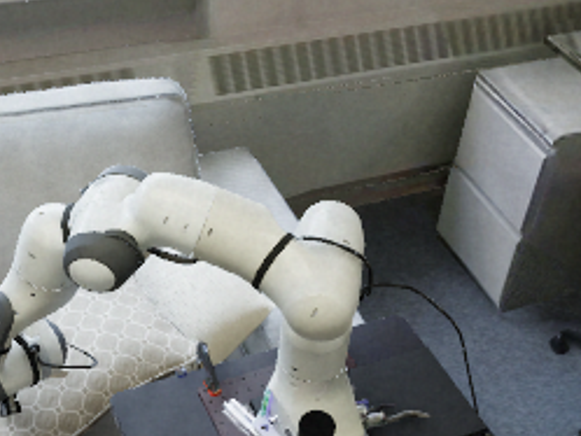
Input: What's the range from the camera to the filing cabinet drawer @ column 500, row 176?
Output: About 9.3 feet
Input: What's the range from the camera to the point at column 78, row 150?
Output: About 7.5 feet
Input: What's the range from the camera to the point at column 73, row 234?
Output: About 4.6 feet
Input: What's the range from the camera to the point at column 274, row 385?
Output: About 5.2 feet
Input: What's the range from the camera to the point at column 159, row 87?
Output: About 7.8 feet
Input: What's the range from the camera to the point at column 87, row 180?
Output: About 7.5 feet
